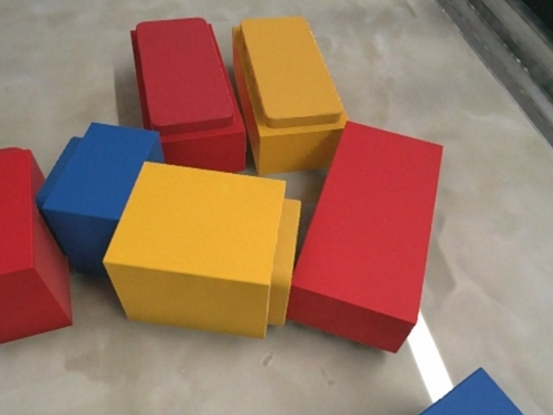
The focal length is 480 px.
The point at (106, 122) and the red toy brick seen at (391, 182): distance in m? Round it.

0.11 m

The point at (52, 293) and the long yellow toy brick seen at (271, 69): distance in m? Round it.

0.10 m

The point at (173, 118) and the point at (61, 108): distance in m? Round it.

0.06 m

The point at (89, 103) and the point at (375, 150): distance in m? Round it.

0.11 m

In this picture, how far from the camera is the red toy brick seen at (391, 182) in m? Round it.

0.14 m

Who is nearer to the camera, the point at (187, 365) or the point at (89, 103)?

the point at (187, 365)

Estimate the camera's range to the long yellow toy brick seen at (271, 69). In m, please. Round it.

0.17 m

